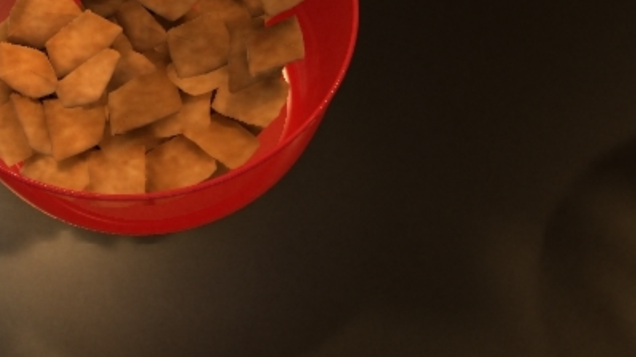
- depth from camera for the surface at x=373, y=75
a. 14.9 in b. 7.1 in c. 31.1 in
- a
- Depth of the surface at x=106, y=192 from the viewer?
a. 19.7 in b. 13.3 in
- b
- Guess how far the surface at x=15, y=39 is from the lens.
a. 6.2 in b. 9.4 in c. 14.1 in d. 21.2 in
- c
- Let me know whether the surface at x=314, y=195 is farther from the camera than 6.6 in.
a. Yes b. No
- a
- What is the Euclidean distance between the surface at x=74, y=335 and the surface at x=15, y=39?
a. 5.4 in b. 2.4 in c. 3.6 in
- c
